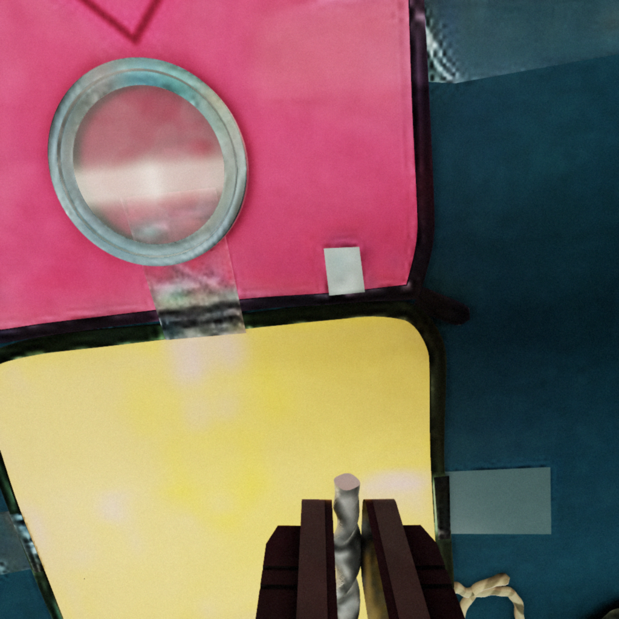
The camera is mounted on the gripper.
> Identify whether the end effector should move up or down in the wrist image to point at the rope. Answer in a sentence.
It's down.
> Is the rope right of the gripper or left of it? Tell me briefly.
Confirmed: right.
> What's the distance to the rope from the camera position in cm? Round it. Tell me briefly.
Depth: 32 centimeters.
